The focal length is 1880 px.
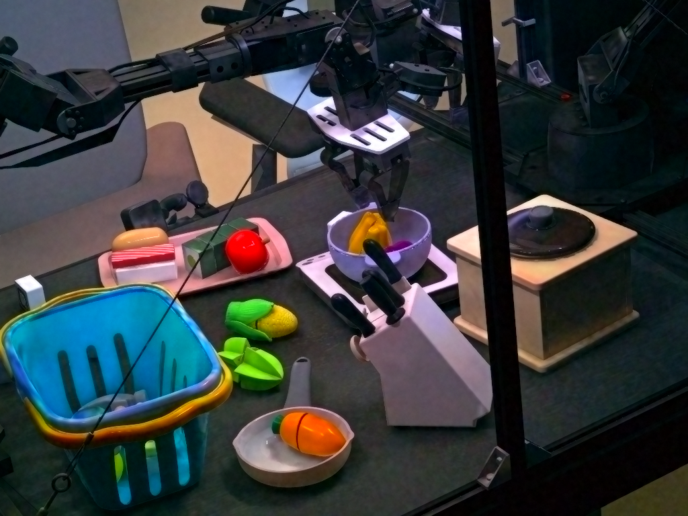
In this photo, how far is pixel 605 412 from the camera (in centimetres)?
192.7

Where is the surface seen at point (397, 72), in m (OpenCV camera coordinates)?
(0.058, -0.200, 2.030)

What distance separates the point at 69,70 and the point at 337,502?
0.513 meters

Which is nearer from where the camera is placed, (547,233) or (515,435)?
(515,435)

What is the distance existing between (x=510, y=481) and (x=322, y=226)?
2.073ft

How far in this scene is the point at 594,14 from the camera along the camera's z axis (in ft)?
8.204

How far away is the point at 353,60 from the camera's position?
196.3 cm

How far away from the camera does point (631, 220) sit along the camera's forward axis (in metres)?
2.257

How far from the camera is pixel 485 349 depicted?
2061 millimetres

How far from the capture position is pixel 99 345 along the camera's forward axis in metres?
1.998

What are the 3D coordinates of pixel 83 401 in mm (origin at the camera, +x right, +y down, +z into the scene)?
(-277, 153, 2005)

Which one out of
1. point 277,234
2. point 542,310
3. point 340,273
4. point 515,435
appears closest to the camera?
point 515,435

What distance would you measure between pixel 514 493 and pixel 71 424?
431 millimetres

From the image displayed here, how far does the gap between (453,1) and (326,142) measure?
0.854ft

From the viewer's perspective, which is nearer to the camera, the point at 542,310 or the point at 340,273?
the point at 542,310

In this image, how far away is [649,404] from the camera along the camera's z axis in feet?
6.255

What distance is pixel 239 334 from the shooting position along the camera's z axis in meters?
2.146
